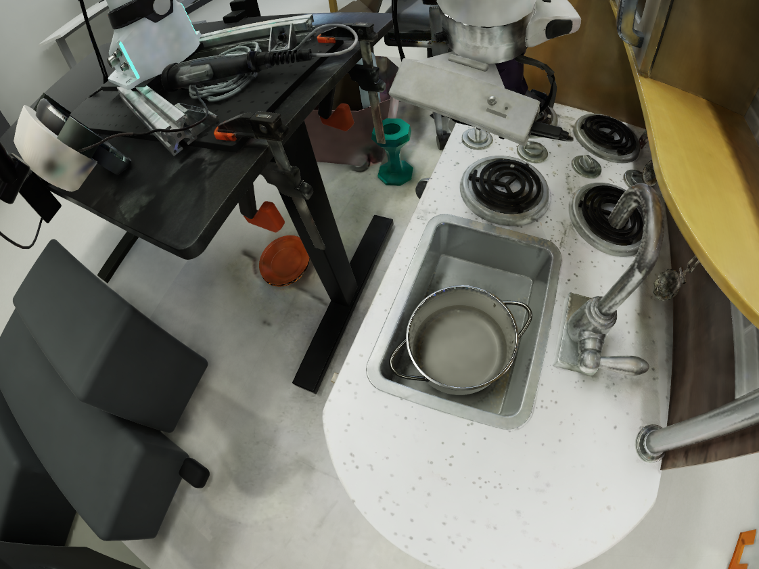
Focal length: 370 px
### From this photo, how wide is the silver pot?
12.9 centimetres

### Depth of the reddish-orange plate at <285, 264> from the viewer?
Roughly 111.9 centimetres.

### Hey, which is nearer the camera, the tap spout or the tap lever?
The closer one is the tap spout.

